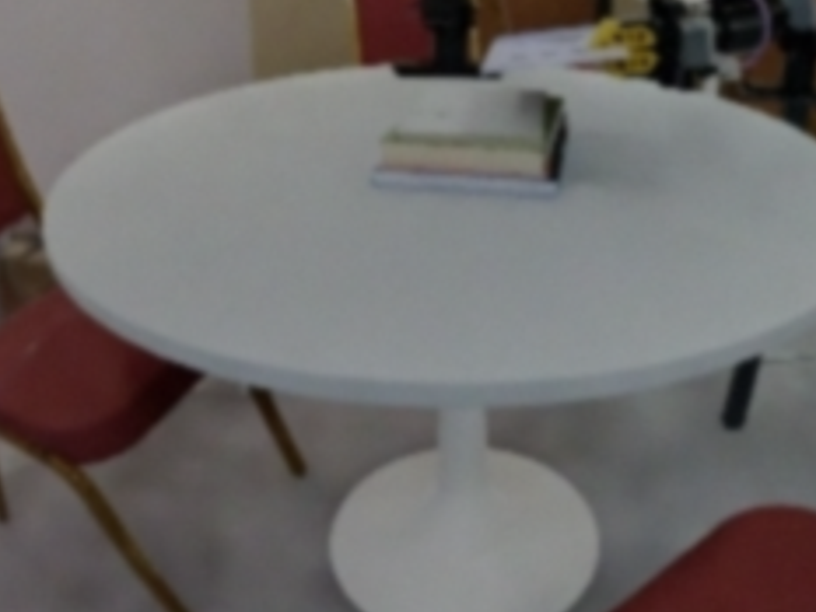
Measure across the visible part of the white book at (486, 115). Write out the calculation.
Real span ~ 14.7 cm
Endpoints: (410, 115), (542, 115)
Apparent span = 542 - 410 = 132 px
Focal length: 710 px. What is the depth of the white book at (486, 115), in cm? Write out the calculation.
Distance from the camera = focal length * real span / apparent span = 710 * 14.7 / 132 = 79.1 cm
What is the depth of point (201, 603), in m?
1.02
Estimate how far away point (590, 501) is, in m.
1.27
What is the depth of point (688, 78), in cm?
69.6
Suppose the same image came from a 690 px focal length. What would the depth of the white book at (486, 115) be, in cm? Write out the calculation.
Distance from the camera = focal length * real span / apparent span = 690 * 14.7 / 132 = 76.8 cm
